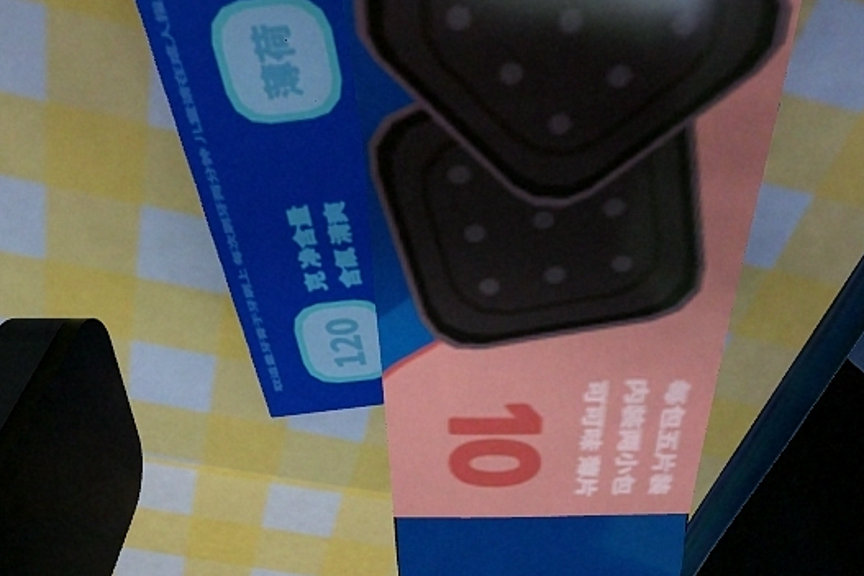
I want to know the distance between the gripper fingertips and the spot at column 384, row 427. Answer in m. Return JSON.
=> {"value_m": 0.239}
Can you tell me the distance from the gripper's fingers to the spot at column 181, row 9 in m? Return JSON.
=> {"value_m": 0.136}
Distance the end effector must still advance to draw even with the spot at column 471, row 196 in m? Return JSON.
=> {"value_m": 0.030}
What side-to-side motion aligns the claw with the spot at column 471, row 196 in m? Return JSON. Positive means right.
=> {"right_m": -0.010}
